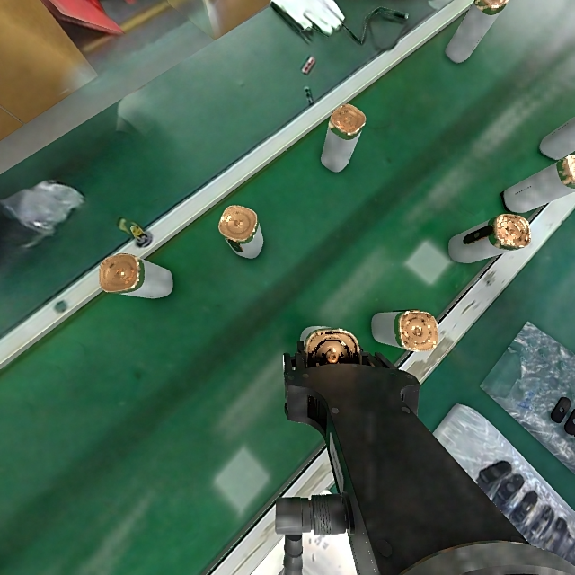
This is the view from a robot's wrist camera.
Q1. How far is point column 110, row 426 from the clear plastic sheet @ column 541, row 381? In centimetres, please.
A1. 65.3 cm

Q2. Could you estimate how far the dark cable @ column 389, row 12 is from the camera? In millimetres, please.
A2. 401 mm

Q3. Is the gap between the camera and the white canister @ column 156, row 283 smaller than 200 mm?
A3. No

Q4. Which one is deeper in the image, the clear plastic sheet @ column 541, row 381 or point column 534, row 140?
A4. Point column 534, row 140

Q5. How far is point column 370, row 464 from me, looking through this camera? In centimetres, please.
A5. 6.7 cm

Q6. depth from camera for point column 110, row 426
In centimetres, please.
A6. 26.5 cm

